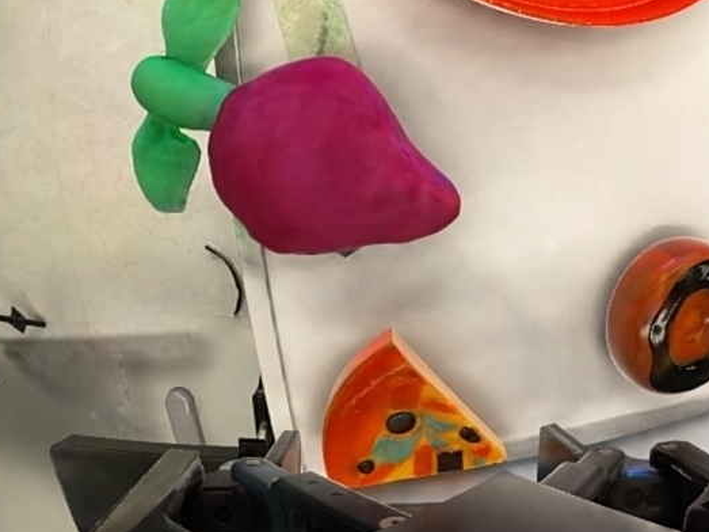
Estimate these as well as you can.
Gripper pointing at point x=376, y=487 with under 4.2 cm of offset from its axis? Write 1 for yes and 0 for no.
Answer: 1
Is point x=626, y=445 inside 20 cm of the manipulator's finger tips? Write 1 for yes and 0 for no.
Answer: 1
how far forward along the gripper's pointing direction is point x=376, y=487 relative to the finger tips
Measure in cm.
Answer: 1.1 cm
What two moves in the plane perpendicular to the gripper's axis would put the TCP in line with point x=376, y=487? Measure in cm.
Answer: 1.6 cm to the left; 2.1 cm down
